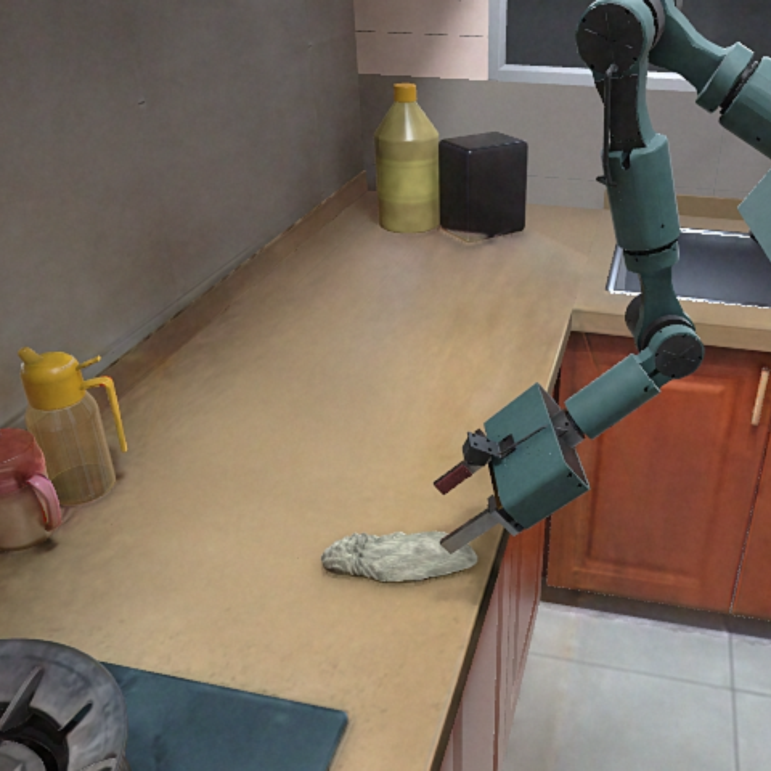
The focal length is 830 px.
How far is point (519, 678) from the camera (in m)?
1.565
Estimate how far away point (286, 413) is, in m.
1.167
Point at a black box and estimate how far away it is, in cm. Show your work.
Pixel: (465, 179)
Endpoints: (483, 133), (483, 239)
Span in the image = 239 − 133 = 106 px
Physical span ≈ 22.2 cm
Distance from the camera = focal length × physical span / span in the image = 830 × 22.2 / 106 = 173.8 cm
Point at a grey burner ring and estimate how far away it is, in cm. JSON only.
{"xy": [74, 683], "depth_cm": 66.3}
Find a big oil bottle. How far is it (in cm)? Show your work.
Pixel: (395, 158)
Endpoints: (406, 83), (406, 232)
Span in the image = 232 − 83 = 149 px
Physical span ≈ 30.7 cm
Distance from the camera = focal length × physical span / span in the image = 830 × 30.7 / 149 = 171.0 cm
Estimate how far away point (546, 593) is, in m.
1.929
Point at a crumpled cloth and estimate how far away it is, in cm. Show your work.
Pixel: (339, 559)
Endpoints: (321, 557), (476, 557)
Span in the image = 476 − 321 = 155 px
Physical span ≈ 16.5 cm
Distance from the camera = focal length × physical span / span in the image = 830 × 16.5 / 155 = 88.4 cm
